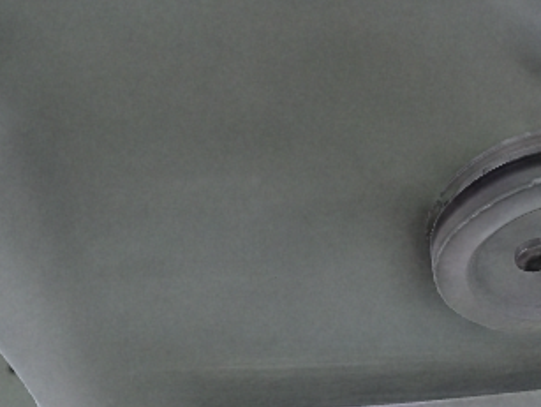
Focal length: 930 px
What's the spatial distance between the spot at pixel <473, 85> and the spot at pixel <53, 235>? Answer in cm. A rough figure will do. 8 centimeters
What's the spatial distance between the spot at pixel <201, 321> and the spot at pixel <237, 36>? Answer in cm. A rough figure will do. 7 centimeters
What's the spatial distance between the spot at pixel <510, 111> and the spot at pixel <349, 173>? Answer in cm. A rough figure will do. 3 centimeters
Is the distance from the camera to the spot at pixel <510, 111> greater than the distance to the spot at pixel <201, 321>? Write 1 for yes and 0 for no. 0
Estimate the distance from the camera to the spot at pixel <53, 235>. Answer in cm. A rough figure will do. 17 centimeters
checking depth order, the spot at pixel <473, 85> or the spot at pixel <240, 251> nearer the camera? the spot at pixel <473, 85>
